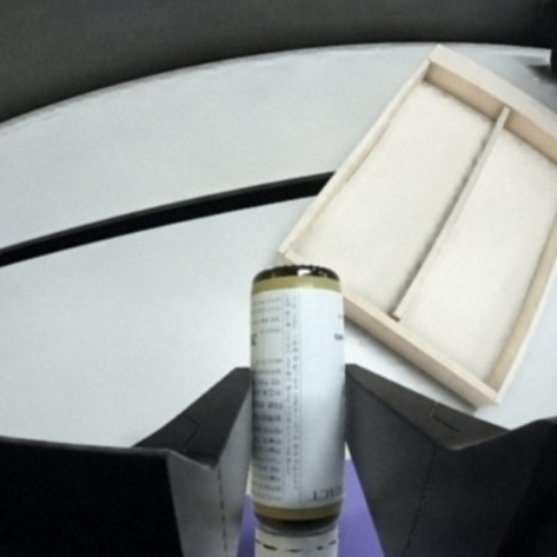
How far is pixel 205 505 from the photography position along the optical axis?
0.152 feet

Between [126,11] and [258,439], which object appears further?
[126,11]

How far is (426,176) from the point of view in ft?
1.065

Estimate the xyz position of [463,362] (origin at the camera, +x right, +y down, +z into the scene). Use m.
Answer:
(0.131, 0.058, 0.272)

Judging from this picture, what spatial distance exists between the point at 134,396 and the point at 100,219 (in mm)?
143

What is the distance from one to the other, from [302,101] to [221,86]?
0.076 m

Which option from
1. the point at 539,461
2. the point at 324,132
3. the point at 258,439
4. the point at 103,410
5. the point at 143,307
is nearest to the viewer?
the point at 539,461

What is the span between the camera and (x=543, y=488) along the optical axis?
3.7 cm

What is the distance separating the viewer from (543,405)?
262 mm

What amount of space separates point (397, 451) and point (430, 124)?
34.5 centimetres

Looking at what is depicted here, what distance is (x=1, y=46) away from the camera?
10.73 inches

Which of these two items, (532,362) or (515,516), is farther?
(532,362)

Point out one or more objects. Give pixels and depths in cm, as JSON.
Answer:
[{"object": "white bottle", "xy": [294, 497], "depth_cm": 8.4}, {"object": "wooden tray", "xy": [481, 187], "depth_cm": 32.3}]

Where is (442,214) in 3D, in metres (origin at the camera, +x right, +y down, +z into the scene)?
(0.130, -0.051, 0.312)

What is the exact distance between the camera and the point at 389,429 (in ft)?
0.241

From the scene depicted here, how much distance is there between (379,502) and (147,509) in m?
0.059

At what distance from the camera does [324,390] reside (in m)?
0.092

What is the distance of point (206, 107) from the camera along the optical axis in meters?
0.349
